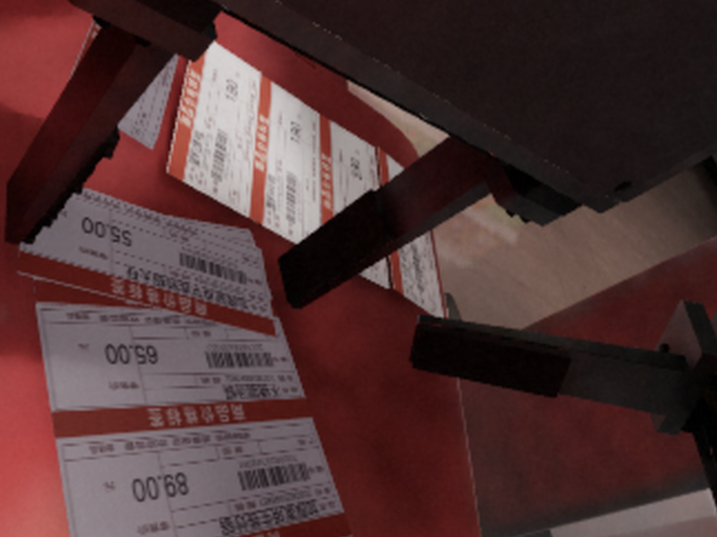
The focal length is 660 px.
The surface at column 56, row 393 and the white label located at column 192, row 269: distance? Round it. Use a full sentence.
As the crow flies, the surface at column 56, row 393 to the white label located at column 192, row 269 is 7 cm.
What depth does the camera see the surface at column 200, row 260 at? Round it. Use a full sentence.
The range from the camera to the surface at column 200, row 260 is 22 cm.
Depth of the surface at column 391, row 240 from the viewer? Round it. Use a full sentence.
From where the picture was taken, the surface at column 391, row 240 is about 21 cm away.
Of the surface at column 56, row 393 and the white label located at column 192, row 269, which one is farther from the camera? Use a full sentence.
Comparing the surface at column 56, row 393 and the white label located at column 192, row 269, the more distant object is the white label located at column 192, row 269.
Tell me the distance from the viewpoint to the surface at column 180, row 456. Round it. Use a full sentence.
The distance from the camera to the surface at column 180, row 456 is 18 cm.
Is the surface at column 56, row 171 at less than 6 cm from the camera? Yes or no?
No
